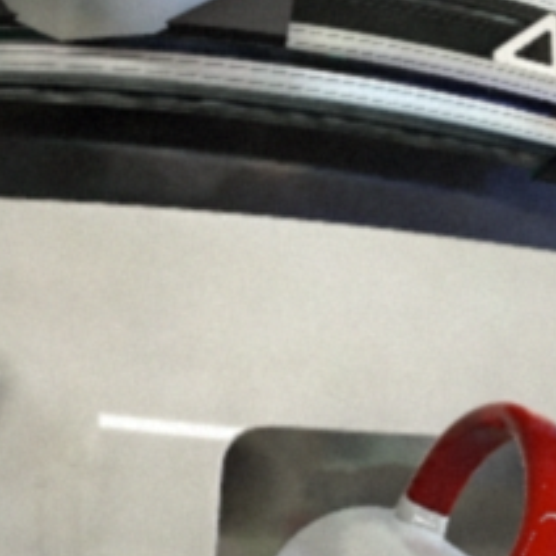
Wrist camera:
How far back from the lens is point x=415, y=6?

Approx. 30.8 centimetres.

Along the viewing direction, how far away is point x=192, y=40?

Approx. 27.1 centimetres.

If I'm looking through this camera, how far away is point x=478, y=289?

Approx. 26.1 centimetres.

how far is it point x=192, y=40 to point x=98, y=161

Approx. 7.5 centimetres.

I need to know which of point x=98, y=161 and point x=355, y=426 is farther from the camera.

Point x=98, y=161.

